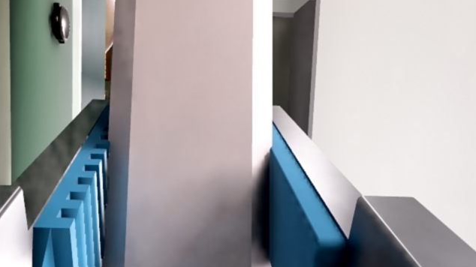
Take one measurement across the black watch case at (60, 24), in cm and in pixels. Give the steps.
Actual size ~ 5.3 cm
Endpoints: (60, 3), (60, 43)
Size in the image = 43 - 3 = 40 px
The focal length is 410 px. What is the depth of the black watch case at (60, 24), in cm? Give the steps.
Depth = focal length * actual size / size in the image = 410 * 5.3 / 40 = 54.3 cm
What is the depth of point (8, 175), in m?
0.404
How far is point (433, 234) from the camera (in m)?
0.035
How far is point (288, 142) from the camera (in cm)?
6.8
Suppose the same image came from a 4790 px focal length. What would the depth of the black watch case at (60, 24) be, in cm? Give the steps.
Depth = focal length * actual size / size in the image = 4790 * 5.3 / 40 = 634.7 cm
